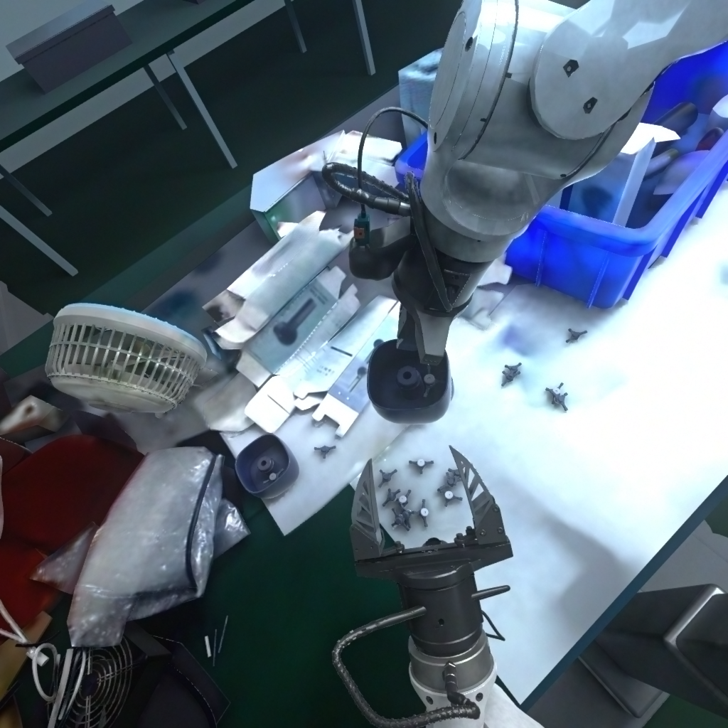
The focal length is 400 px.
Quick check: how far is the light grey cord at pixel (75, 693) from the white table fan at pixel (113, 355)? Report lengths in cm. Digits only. 47
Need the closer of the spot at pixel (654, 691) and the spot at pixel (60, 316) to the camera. spot at pixel (60, 316)
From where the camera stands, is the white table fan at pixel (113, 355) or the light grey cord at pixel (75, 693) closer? light grey cord
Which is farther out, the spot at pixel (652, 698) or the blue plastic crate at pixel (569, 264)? spot at pixel (652, 698)
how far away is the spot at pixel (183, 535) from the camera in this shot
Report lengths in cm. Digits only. 55
